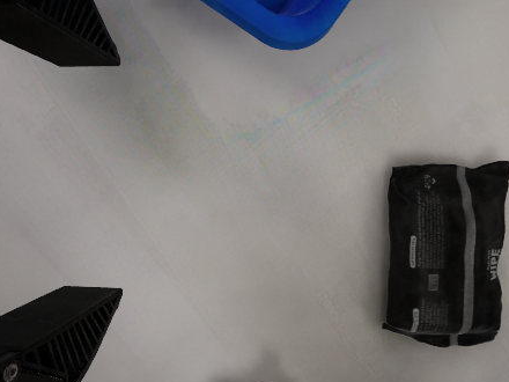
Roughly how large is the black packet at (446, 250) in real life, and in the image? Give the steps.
Physical size ≈ 13.9 cm
Opposite edges: (442, 347), (450, 164)
Size in the image = √((450 − 442)² + (347 − 164)²) = 183 px
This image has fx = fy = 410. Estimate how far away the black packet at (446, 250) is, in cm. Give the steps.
Distance from the camera = focal length × physical size / size in the image = 410 × 13.9 / 183 = 31.1 cm
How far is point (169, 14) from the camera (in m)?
0.269
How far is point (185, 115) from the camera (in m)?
0.280
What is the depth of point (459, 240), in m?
0.287
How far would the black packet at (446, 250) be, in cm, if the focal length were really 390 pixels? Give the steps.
Distance from the camera = focal length × physical size / size in the image = 390 × 13.9 / 183 = 29.6 cm
